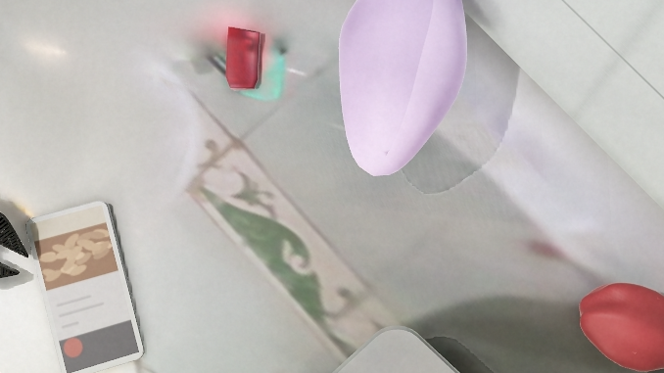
How far away does the mobile phone located at x=71, y=264 sit from the point where this was shot? Use metres.
Answer:
1.039 m
Is distance camera to point x=135, y=319 smaller than 0.7 m?
Answer:
No
Where along the depth axis is point x=644, y=204, counting from the camera? Use metres.
Answer:
1.036 m
